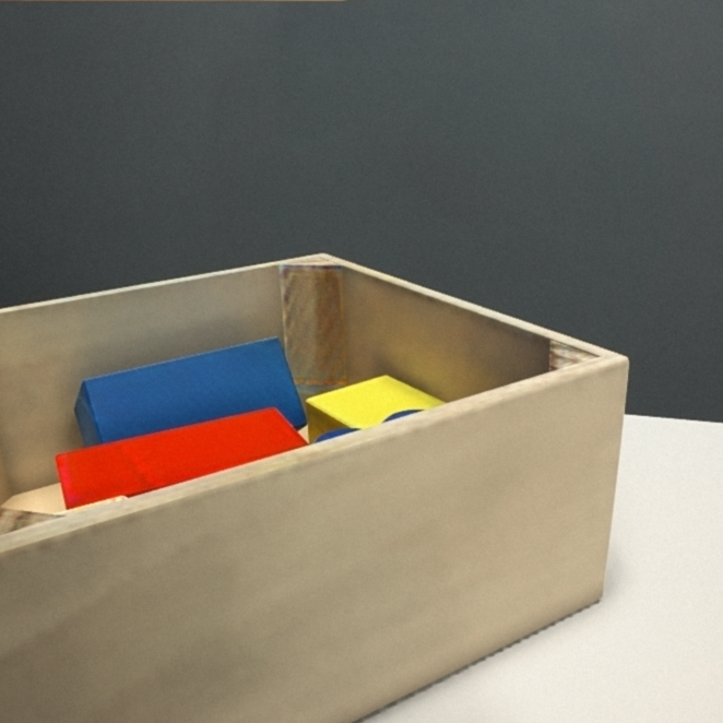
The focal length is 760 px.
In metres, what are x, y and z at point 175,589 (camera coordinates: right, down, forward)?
(-0.029, 0.035, 0.116)

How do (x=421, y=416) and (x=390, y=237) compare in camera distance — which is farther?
(x=390, y=237)

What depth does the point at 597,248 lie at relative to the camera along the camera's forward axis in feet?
4.174

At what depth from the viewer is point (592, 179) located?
123.7cm

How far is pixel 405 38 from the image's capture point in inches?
49.17

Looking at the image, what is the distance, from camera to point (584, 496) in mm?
164

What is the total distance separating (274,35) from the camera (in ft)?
4.305

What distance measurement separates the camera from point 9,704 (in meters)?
0.107

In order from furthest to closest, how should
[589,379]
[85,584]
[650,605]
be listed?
[650,605]
[589,379]
[85,584]

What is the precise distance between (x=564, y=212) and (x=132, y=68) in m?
0.822

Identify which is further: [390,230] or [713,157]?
[390,230]

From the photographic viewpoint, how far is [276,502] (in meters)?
0.121

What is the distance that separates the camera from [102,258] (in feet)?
5.207

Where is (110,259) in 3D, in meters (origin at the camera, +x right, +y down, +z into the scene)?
(-0.520, -0.212, 1.581)

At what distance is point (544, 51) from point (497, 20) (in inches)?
3.45

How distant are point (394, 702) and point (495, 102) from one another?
3.965 ft

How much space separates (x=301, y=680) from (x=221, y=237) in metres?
1.403

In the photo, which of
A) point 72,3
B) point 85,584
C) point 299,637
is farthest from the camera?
point 72,3

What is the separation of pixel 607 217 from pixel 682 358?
0.884 feet

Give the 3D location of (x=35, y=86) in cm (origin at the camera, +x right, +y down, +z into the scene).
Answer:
(-63.6, -53.6, 149.1)

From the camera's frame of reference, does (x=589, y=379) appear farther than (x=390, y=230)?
No

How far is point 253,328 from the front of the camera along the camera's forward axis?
0.252 metres

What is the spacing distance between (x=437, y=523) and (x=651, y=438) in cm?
14.1
